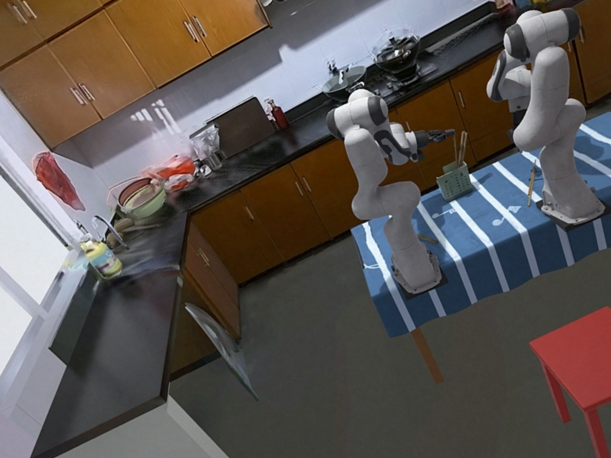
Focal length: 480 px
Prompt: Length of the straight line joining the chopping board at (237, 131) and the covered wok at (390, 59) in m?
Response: 1.22 m

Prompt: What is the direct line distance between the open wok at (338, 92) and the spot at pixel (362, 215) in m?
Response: 1.71 m

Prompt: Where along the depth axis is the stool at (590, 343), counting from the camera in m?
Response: 1.62 m

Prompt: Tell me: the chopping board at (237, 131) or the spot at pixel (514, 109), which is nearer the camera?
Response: The spot at pixel (514, 109)

